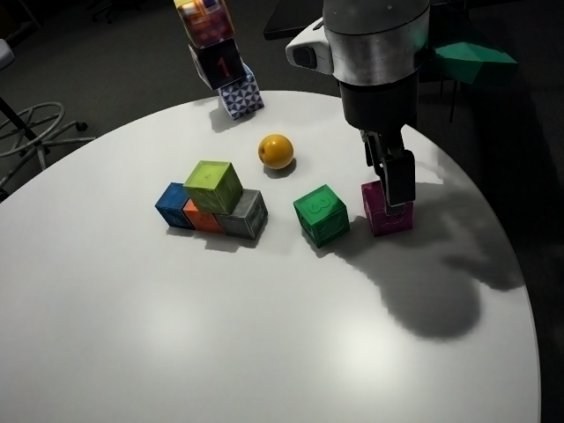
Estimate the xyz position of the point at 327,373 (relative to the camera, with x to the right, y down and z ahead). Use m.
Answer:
(0.050, 0.178, 0.405)

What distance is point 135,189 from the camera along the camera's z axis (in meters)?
0.719

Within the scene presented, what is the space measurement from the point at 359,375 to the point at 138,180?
55.7 cm

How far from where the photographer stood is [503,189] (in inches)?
54.47

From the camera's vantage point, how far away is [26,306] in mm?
588

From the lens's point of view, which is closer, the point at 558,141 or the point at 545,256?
the point at 545,256

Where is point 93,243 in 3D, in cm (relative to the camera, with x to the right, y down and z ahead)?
(-33.0, 5.6, 64.5)

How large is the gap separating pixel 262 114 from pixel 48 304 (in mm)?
519

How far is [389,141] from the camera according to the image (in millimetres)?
374

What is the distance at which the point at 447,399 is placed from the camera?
361 mm

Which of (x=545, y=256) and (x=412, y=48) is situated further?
(x=545, y=256)

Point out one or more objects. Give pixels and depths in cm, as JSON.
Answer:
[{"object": "blue block", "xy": [172, 197], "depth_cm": 59.0}, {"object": "yellow green block", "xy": [219, 194], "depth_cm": 50.7}, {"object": "orange red block", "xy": [207, 222], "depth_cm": 57.2}, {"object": "gray block", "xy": [251, 209], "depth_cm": 53.6}, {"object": "patterned cube", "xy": [240, 106], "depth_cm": 76.9}]

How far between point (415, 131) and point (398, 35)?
35.9 centimetres

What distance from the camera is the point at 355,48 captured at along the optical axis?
0.300m

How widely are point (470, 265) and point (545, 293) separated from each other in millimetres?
886

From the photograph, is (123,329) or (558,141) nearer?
(123,329)

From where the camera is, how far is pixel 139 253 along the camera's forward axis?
1.972 ft

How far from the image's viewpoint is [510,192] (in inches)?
53.86
